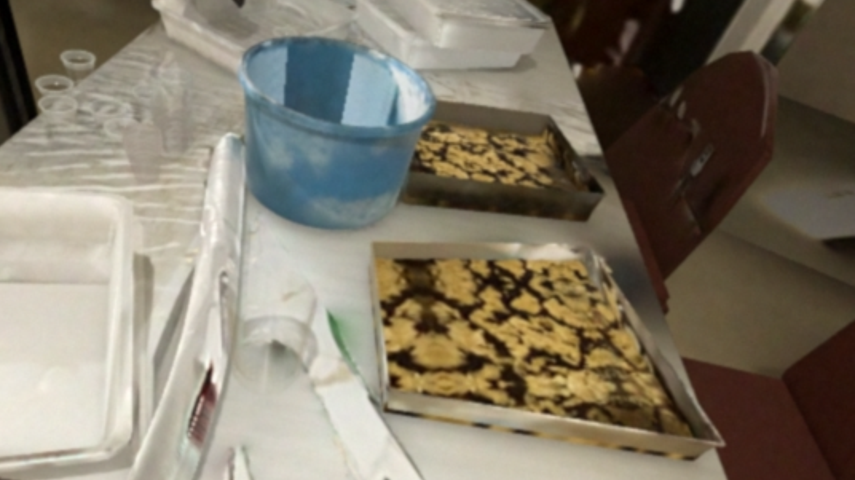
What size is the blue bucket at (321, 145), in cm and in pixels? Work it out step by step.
True size: about 21.7 cm
Edge pixels: (244, 113), (413, 155)
Apparent size = sqrt((413 - 244)^2 + (155 - 113)^2) = 174 px
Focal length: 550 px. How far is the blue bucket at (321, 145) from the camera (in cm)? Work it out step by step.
Distance from the camera = focal length * true size / apparent size = 550 * 21.7 / 174 = 68.6 cm
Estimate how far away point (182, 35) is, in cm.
100.9
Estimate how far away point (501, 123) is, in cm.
101.0
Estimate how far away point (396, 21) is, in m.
1.176
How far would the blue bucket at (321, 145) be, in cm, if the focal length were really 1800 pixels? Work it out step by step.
Distance from the camera = focal length * true size / apparent size = 1800 * 21.7 / 174 = 224.5 cm
